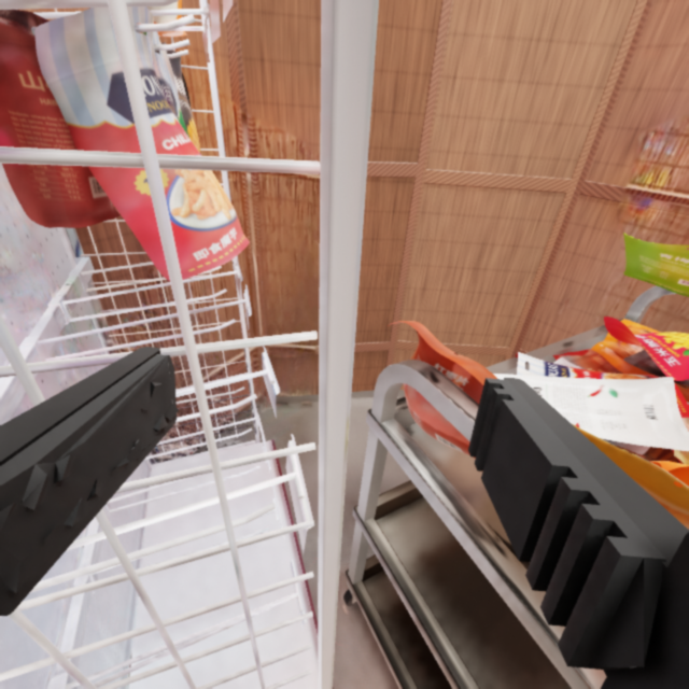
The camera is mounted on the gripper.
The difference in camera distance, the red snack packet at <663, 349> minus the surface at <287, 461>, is 28 centimetres.
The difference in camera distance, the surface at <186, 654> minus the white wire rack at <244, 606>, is 46 centimetres.
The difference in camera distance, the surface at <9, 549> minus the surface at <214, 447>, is -12 centimetres.
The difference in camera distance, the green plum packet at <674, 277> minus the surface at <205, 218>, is 14 centimetres.
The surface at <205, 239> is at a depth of 40 centimetres.
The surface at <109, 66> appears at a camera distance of 32 centimetres.
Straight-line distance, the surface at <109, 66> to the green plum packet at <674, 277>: 75 centimetres.
